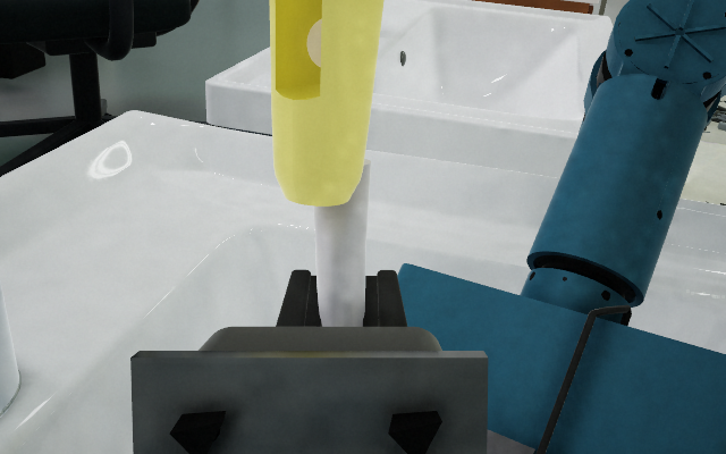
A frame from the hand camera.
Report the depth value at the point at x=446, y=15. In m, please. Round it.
1.14 m

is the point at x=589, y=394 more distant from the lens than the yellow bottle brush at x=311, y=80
Yes

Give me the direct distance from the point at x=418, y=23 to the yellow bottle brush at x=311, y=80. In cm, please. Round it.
97 cm

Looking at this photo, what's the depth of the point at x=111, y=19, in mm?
1156 mm

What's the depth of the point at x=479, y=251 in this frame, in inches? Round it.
16 in

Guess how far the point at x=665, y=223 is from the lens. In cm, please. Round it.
27 cm

